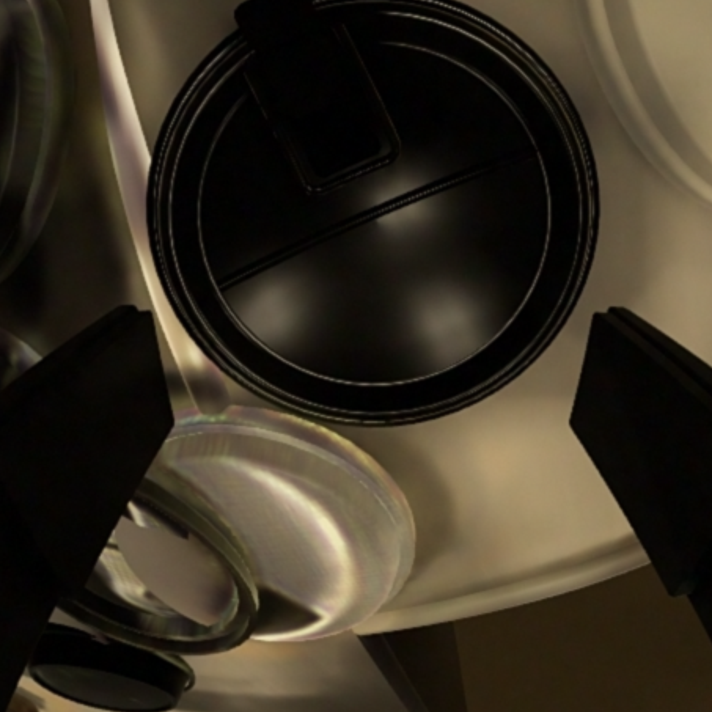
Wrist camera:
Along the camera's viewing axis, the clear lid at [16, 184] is 7.1 cm out.
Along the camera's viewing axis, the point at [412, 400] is 8.7 cm out.
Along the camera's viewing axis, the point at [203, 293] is 8.0 cm out.
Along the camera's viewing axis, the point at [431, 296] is 8.1 cm out.
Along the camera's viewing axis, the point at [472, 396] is 8.5 cm out.
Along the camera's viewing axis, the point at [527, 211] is 7.4 cm out.
